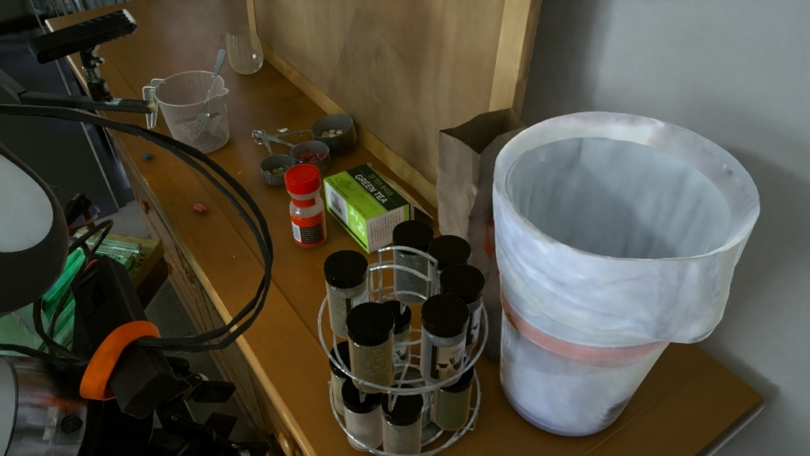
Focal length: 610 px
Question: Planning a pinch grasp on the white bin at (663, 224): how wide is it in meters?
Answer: About 0.205 m

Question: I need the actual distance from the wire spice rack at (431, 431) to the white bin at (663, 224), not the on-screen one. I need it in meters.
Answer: About 0.357 m

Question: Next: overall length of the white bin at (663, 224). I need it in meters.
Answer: About 0.302 m

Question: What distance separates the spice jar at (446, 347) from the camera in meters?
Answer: About 0.565 m

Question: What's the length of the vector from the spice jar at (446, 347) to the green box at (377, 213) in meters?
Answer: About 0.396 m

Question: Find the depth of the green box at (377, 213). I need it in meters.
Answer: About 0.929 m

